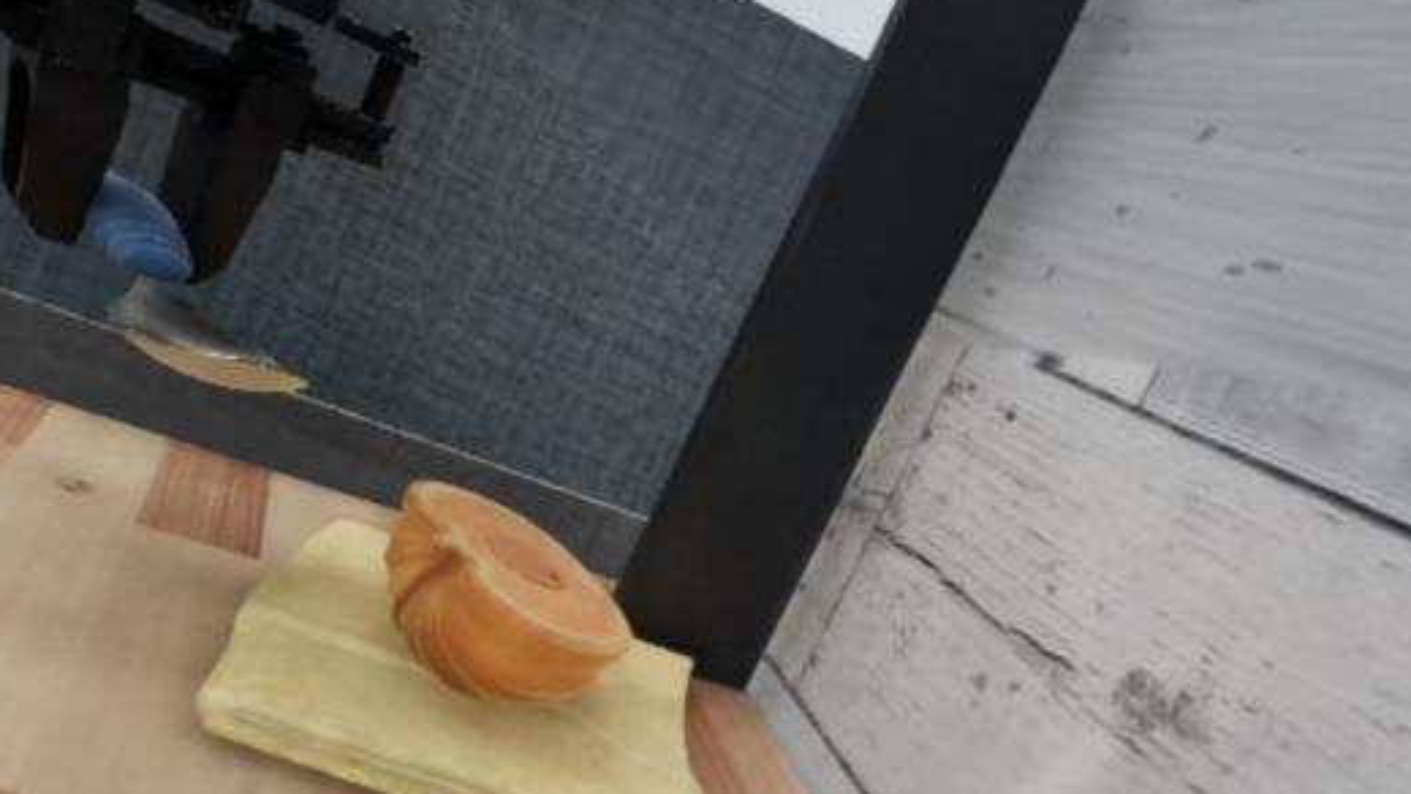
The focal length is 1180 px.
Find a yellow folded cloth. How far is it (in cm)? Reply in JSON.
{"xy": [303, 705], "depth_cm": 21.3}
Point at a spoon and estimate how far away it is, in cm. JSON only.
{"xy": [153, 295], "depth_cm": 22.3}
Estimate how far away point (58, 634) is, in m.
0.22
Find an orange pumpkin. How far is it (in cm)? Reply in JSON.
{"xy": [468, 580], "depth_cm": 22.8}
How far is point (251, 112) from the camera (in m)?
0.24
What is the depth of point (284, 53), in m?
0.25
